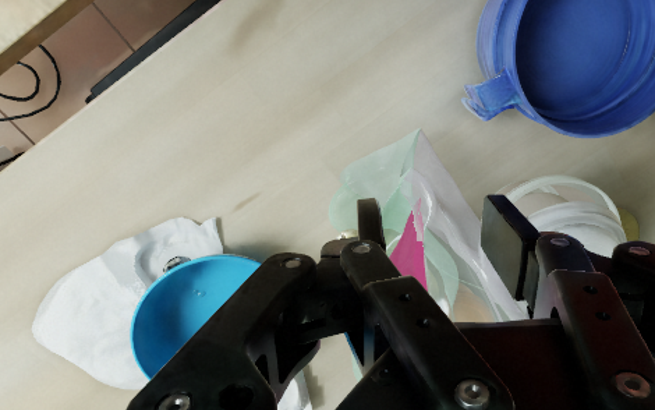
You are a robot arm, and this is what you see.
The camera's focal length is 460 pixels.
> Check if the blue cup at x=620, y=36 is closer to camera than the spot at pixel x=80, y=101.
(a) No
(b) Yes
(b)
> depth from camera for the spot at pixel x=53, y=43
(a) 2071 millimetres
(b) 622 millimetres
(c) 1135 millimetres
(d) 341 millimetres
(c)
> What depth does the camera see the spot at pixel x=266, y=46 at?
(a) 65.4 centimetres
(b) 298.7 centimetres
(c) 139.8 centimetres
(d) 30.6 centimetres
(d)
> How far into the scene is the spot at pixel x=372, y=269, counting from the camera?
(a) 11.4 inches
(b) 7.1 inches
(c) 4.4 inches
(c)
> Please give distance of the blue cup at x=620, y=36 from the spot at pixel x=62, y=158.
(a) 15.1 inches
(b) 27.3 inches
(a)
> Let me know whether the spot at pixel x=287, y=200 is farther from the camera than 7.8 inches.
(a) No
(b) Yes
(b)
